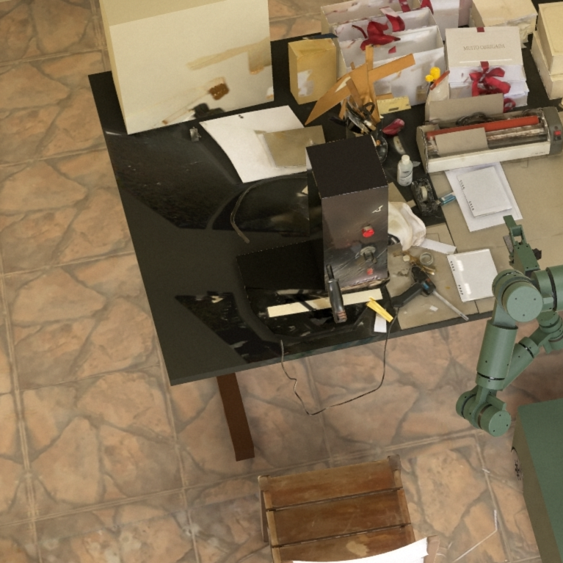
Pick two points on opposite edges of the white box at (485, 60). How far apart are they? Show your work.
Actual span ≈ 21.5 cm
Edges: (445, 63), (522, 59)
Span in the image = √((522 − 445)² + (63 − 59)²) = 77 px
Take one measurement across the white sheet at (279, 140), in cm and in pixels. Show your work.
Actual span ≈ 28.3 cm
Edges: (224, 151), (323, 132)
Span in the image = √((323 − 224)² + (151 − 132)²) = 101 px
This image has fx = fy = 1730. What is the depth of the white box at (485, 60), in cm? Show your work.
Depth = focal length × actual span ÷ span in the image = 1730 × 21.5 ÷ 77 = 483.1 cm
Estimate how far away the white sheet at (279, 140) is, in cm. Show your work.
Depth = focal length × actual span ÷ span in the image = 1730 × 28.3 ÷ 101 = 484.7 cm
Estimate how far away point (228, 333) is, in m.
4.56
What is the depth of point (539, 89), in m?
5.03
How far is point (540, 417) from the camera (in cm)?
498.4
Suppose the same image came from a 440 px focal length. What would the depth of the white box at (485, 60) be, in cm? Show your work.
Depth = focal length × actual span ÷ span in the image = 440 × 21.5 ÷ 77 = 122.9 cm
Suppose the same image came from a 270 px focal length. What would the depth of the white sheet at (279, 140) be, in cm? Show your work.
Depth = focal length × actual span ÷ span in the image = 270 × 28.3 ÷ 101 = 75.7 cm
